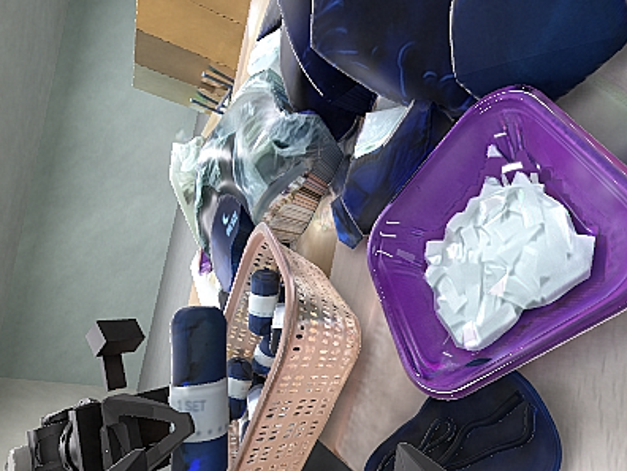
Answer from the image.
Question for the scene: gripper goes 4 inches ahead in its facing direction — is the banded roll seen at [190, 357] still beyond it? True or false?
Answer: True
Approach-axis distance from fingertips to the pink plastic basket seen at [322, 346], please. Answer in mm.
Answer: 262 millimetres
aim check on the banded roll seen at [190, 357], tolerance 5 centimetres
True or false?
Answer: False
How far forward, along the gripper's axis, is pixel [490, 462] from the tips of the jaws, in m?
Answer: 0.124 metres
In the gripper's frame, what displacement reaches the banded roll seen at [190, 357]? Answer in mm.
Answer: 57 millimetres left, 58 millimetres down and 159 millimetres forward
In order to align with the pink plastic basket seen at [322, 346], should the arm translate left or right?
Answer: Right
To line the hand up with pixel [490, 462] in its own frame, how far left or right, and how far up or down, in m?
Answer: 0.151 metres right and 0.118 metres down
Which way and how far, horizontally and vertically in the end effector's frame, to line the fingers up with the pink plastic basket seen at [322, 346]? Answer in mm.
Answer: 54 millimetres right and 105 millimetres down
